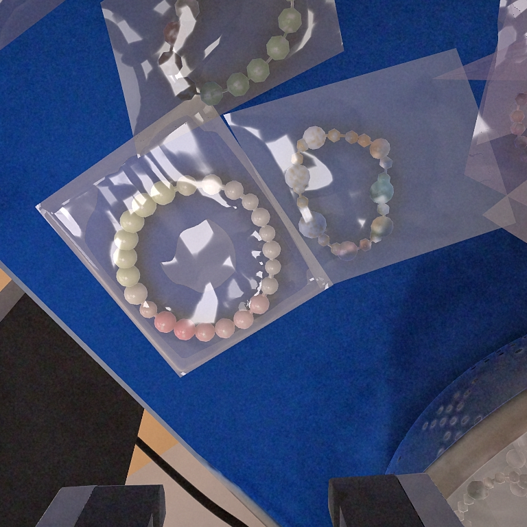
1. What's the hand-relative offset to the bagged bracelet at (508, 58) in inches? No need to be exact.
3 inches right; 4 inches up; 4 inches forward.
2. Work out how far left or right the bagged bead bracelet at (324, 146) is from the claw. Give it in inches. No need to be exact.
1 inch right.
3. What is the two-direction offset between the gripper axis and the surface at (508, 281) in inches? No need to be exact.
4 inches right; 1 inch up.
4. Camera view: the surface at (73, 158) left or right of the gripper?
Left.
